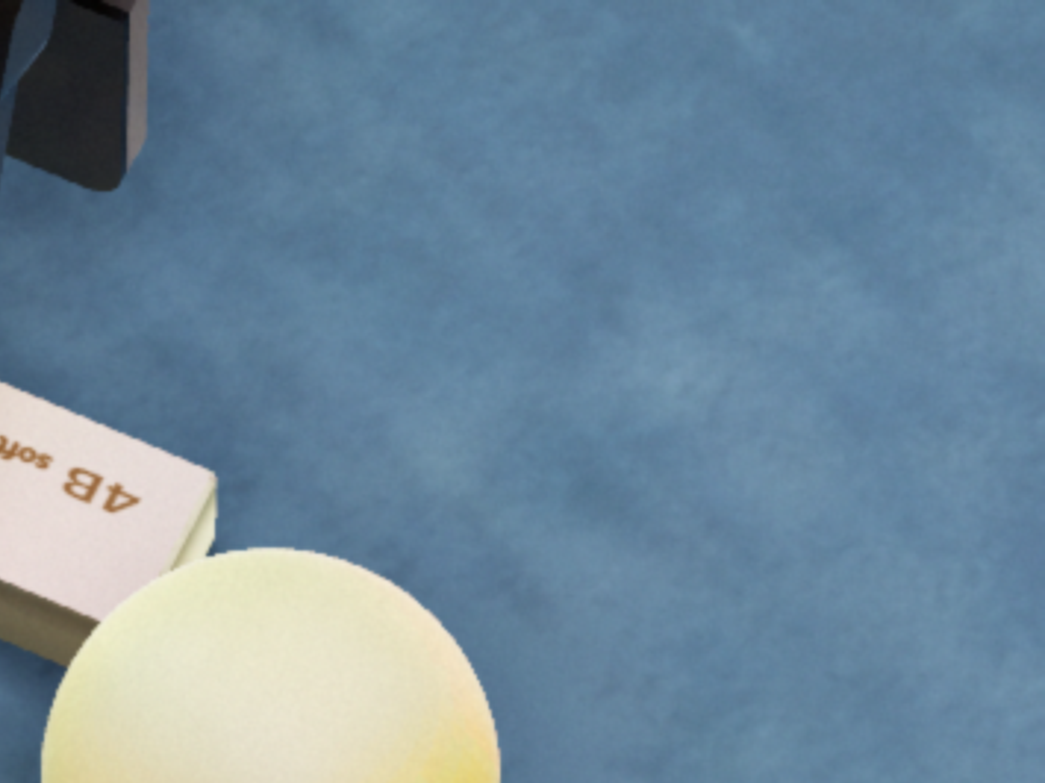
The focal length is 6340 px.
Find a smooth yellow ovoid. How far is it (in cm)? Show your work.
Position in the image: (316, 728)
Endpoints: (41, 777), (500, 777)
Span in pixels = 500 - 41 = 459 px
Physical span ≈ 5.0 cm
Distance from the camera = focal length × physical span / span in pixels = 6340 × 5.0 / 459 = 69.1 cm
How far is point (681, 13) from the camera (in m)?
0.771
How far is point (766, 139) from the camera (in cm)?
76.2
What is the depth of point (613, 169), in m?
0.761
